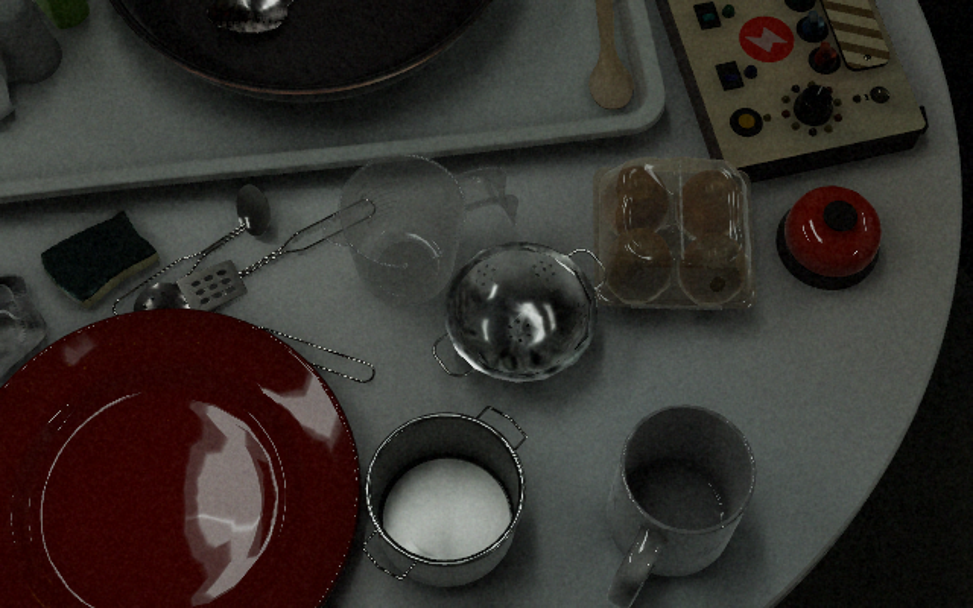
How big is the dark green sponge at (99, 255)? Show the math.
Physical size ≈ 6.5 cm
Edges: (56, 286), (136, 231)
Apparent size = sqrt((136 - 56)^2 + (286 - 231)^2) = 97 px
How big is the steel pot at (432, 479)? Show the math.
Physical size ≈ 10.9 cm
Edges: (441, 586), (449, 412)
Apparent size = sqrt((449 - 441)^2 + (586 - 412)^2) = 174 px
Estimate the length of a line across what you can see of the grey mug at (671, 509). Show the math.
Physical size ≈ 8.1 cm
Edges: (609, 492), (735, 528)
Apparent size = sqrt((735 - 609)^2 + (528 - 492)^2) = 131 px
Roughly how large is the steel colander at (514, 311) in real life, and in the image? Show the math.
Physical size ≈ 10.1 cm
Edges: (444, 303), (597, 322)
Apparent size = sqrt((597 - 444)^2 + (322 - 303)^2) = 154 px
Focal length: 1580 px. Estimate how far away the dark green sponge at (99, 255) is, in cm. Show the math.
Distance from the camera = focal length * physical size / apparent size = 1580 * 6.5 / 97 = 105.9 cm
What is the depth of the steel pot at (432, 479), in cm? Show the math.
Distance from the camera = focal length * physical size / apparent size = 1580 * 10.9 / 174 = 99.0 cm
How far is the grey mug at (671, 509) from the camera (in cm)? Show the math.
Distance from the camera = focal length * physical size / apparent size = 1580 * 8.1 / 131 = 97.7 cm
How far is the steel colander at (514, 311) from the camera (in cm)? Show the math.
Distance from the camera = focal length * physical size / apparent size = 1580 * 10.1 / 154 = 103.6 cm
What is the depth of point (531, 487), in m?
1.029
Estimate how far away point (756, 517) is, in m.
1.023
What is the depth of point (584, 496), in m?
1.027
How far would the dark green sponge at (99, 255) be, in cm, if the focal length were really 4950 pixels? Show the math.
Distance from the camera = focal length * physical size / apparent size = 4950 * 6.5 / 97 = 331.7 cm
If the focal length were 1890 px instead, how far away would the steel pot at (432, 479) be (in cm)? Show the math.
Distance from the camera = focal length * physical size / apparent size = 1890 * 10.9 / 174 = 118.4 cm
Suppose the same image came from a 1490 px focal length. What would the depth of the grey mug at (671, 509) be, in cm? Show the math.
Distance from the camera = focal length * physical size / apparent size = 1490 * 8.1 / 131 = 92.1 cm
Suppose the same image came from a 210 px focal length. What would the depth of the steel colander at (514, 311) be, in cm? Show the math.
Distance from the camera = focal length * physical size / apparent size = 210 * 10.1 / 154 = 13.8 cm
